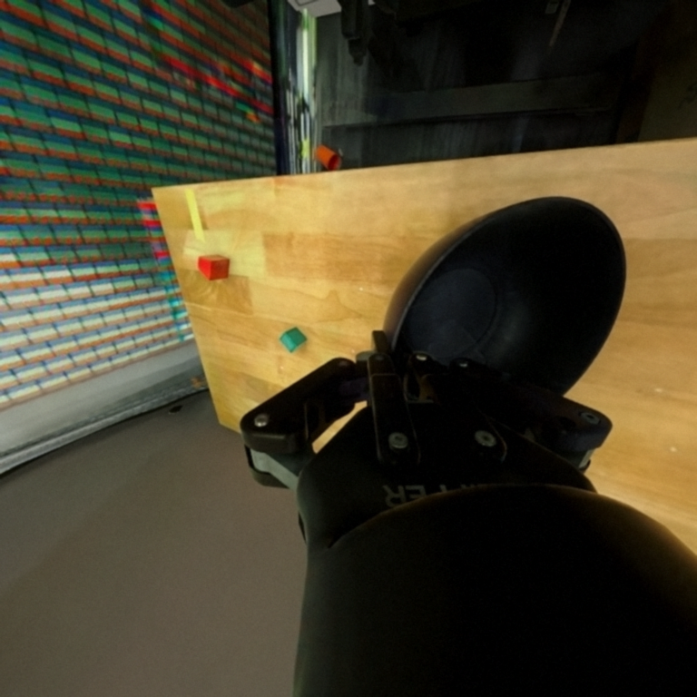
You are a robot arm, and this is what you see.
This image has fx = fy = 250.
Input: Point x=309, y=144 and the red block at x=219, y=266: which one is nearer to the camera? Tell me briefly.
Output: Going with the red block at x=219, y=266.
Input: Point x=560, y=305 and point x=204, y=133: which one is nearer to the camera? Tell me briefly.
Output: Going with point x=560, y=305.
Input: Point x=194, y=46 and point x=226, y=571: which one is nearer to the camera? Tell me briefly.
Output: Going with point x=226, y=571.
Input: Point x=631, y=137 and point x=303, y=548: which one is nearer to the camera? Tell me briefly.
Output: Going with point x=303, y=548.
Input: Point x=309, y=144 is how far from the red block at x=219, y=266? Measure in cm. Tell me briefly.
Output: Just about 83.7 cm.
